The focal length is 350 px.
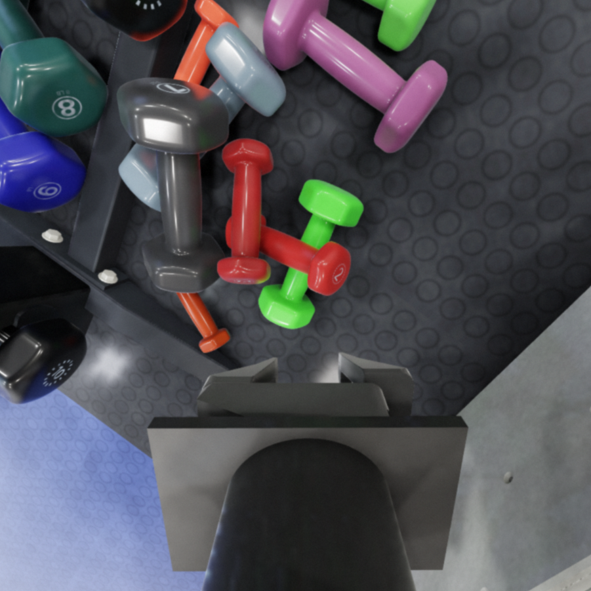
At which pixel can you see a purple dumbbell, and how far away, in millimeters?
(380, 84), 304 millimeters

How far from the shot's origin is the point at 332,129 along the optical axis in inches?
14.66

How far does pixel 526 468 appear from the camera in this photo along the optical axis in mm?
244

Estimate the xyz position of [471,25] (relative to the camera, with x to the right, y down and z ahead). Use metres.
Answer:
(0.157, -0.240, 0.315)

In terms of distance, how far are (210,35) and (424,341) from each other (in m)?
0.390

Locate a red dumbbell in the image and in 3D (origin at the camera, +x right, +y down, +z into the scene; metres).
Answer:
(244, 161), at (-0.051, -0.135, 0.362)

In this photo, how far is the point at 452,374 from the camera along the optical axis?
0.417 meters

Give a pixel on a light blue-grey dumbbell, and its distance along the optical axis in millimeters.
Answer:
[252, 72], 306 millimeters

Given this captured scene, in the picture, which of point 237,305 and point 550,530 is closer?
point 550,530

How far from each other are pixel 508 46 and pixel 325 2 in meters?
0.167

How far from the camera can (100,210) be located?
434mm

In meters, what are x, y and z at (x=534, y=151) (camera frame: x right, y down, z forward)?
(0.226, -0.136, 0.329)

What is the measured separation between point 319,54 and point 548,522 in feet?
1.274

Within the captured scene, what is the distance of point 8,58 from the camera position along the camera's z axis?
31.4cm

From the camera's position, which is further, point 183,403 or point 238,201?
point 183,403

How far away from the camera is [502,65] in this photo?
317 millimetres

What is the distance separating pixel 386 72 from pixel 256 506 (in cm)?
33.5

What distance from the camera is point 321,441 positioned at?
110mm

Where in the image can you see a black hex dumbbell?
(40, 370)

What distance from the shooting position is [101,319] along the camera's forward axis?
1.545 feet

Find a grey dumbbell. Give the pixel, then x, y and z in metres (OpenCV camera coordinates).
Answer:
[197,126], at (-0.076, -0.132, 0.282)

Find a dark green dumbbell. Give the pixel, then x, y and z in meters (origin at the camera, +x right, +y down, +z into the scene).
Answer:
(35, 85), at (-0.227, -0.183, 0.322)

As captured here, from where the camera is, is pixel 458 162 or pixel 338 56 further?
pixel 458 162
